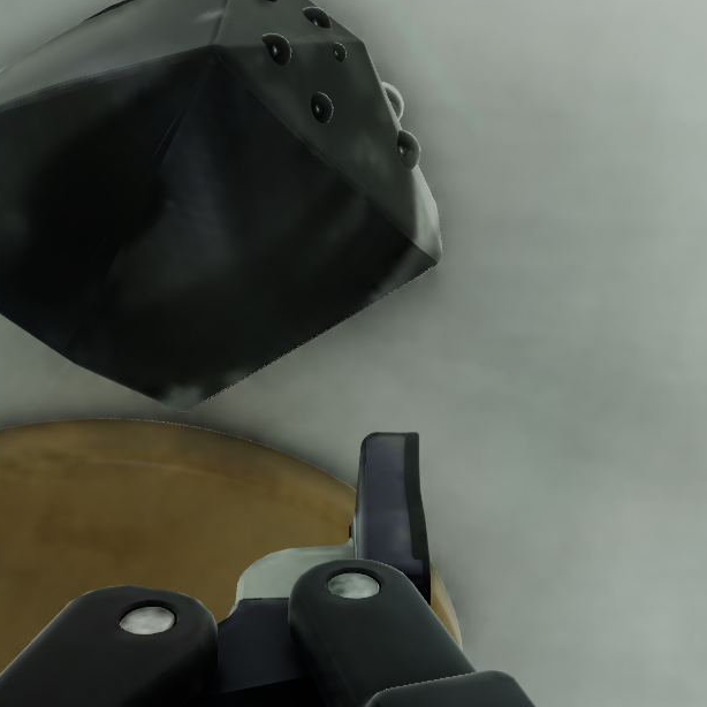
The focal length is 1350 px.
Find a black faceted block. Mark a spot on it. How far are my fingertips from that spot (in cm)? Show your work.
Where the fingertips would meet: pixel (607, 497), depth ≈ 17.1 cm
Black faceted block: pixel (154, 270), depth ≈ 21.3 cm
Forward = object depth − fingertip depth = 21.3 − 17.1 = 4.2 cm
Right of the fingertips ≈ -6.4 cm
Down from the fingertips ≈ -2.9 cm
Total distance = √(forward² + right² + down²) = √(4.2² + (-6.4)² + (-2.9)²) = 8.2 cm
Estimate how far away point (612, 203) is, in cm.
26.3
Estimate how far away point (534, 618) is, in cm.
32.7
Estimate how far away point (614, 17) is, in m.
0.242
